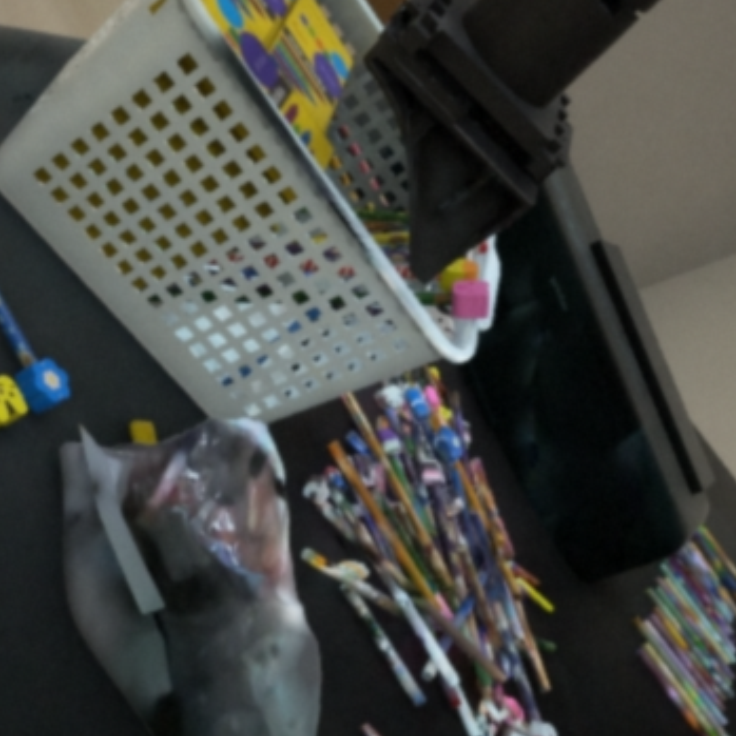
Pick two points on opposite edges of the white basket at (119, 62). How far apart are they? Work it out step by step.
Actual size ~ 22.5 cm
Opposite edges: (118, 9), (442, 358)
Size in the image = sqrt((442 - 118)**2 + (358 - 9)**2) = 476 px
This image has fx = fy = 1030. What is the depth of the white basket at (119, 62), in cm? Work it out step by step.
Distance from the camera = focal length * actual size / size in the image = 1030 * 22.5 / 476 = 48.7 cm
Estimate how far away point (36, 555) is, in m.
0.475
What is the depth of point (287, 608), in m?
0.548
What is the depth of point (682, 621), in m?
1.052
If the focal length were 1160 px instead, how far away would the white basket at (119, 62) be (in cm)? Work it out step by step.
Distance from the camera = focal length * actual size / size in the image = 1160 * 22.5 / 476 = 54.8 cm
